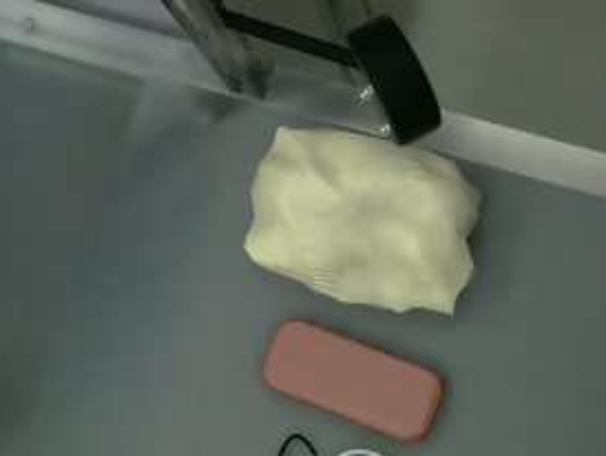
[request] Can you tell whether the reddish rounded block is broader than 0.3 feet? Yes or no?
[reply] no
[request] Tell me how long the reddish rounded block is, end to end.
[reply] 0.5 feet
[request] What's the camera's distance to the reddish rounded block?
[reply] 4.0 feet
